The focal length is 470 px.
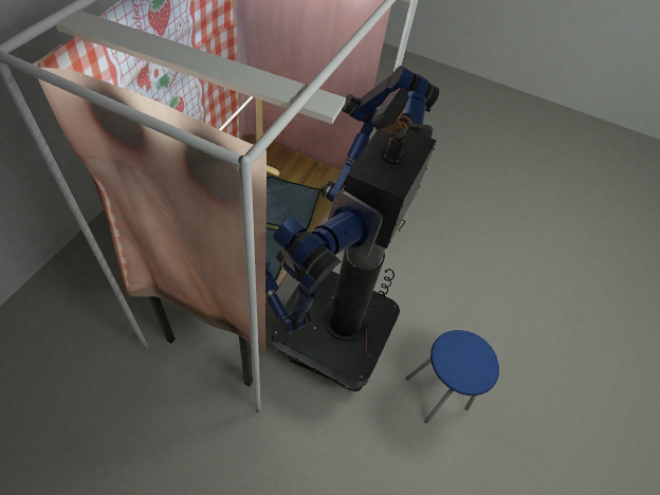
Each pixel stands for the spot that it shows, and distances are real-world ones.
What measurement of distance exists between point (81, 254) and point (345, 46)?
7.433 ft

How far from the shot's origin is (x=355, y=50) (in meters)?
1.914

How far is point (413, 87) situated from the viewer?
166.2cm

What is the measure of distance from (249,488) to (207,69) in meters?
1.868

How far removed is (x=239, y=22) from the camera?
2014 mm

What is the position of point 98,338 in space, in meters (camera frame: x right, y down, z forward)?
(-1.262, 0.500, 2.511)

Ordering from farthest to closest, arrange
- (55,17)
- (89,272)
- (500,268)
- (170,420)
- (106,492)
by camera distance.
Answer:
1. (500,268)
2. (89,272)
3. (170,420)
4. (106,492)
5. (55,17)

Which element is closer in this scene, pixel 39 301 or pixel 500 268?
pixel 39 301

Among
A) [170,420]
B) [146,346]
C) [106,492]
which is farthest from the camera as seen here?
[146,346]

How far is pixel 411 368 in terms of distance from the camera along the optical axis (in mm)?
2618

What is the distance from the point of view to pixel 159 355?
2495 mm

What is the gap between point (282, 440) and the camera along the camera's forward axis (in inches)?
91.19

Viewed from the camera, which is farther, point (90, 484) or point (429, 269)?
point (429, 269)

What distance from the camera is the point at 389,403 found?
97.95 inches

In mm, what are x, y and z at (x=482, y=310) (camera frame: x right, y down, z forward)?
(926, 383, 2891)

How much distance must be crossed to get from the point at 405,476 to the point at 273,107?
1.916m

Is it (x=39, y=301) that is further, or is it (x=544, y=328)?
(x=544, y=328)

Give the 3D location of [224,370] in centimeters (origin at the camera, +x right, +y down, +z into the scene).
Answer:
(-56.4, 66.1, 248.9)

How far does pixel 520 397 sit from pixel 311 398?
1143 millimetres

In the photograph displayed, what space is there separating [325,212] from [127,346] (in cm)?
131.4

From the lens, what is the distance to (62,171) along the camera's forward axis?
8.455ft

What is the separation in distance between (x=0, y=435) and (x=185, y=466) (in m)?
0.904

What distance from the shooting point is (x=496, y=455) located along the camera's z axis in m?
2.395
